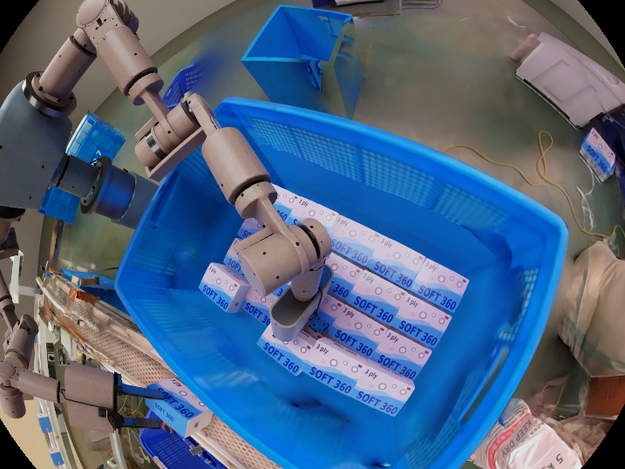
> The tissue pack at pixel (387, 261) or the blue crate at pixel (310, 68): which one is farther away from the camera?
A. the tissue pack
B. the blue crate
B. the blue crate
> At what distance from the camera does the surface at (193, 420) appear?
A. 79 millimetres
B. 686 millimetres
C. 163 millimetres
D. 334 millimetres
D. 334 millimetres
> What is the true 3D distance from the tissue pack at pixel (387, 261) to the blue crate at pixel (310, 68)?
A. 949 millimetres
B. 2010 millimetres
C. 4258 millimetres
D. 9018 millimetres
A. 949 millimetres
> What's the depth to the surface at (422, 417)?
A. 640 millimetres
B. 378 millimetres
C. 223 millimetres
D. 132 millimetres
B. 378 millimetres
